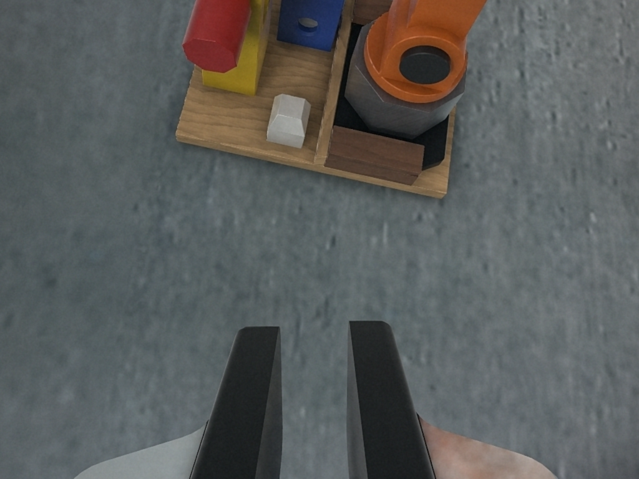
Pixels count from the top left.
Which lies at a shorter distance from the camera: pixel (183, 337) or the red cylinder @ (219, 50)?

red cylinder @ (219, 50)

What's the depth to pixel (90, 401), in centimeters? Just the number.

18.3

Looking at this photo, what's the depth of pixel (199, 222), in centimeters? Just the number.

20.6

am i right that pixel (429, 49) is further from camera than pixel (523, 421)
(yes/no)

no

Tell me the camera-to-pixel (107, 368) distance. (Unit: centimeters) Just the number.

18.7

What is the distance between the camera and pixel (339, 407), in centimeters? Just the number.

19.4

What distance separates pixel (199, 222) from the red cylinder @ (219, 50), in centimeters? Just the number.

6.8

